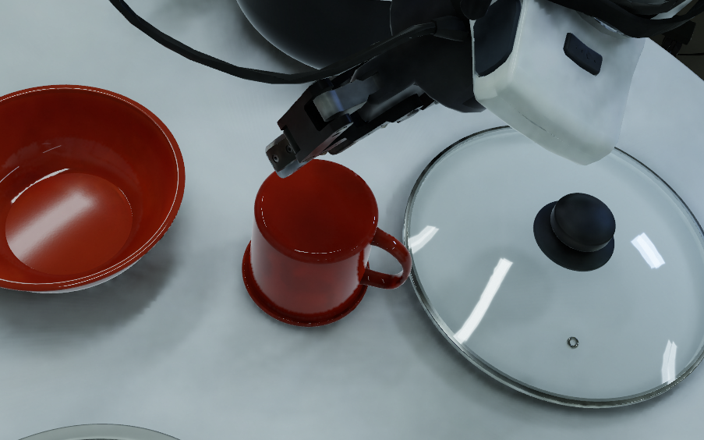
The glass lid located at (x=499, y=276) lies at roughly 21.7 inches from the camera.
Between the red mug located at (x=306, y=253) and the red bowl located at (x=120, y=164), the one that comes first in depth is the red mug.
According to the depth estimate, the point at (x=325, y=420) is 19.9 inches from the camera.
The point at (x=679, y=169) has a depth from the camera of 26.2 inches.
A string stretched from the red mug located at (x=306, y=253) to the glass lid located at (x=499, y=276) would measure 6.0 inches.
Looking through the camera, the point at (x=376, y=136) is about 25.3 inches away.
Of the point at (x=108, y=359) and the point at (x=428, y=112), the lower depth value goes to the point at (x=108, y=359).
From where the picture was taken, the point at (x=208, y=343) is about 20.7 inches away.
